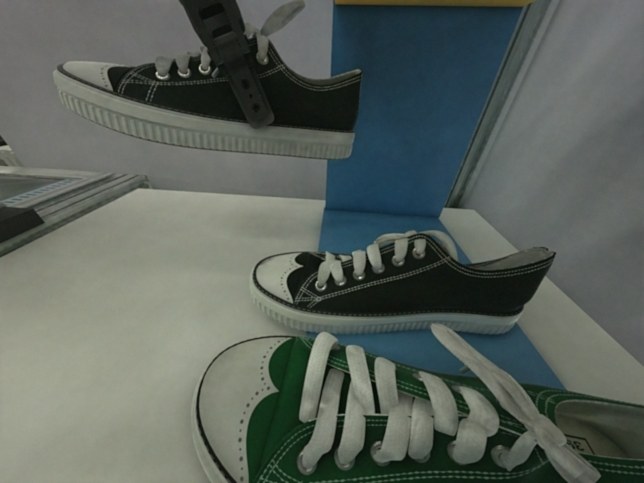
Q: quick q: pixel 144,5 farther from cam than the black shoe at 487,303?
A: Yes.
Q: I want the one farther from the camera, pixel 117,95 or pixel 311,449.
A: Between pixel 117,95 and pixel 311,449, the more distant from the lens is pixel 117,95.
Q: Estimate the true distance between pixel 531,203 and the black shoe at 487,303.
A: The distance separating pixel 531,203 and the black shoe at 487,303 is roughly 24.8 cm.
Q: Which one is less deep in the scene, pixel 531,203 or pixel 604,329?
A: Between pixel 531,203 and pixel 604,329, the one closer to the camera is pixel 604,329.
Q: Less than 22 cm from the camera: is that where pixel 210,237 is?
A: No.
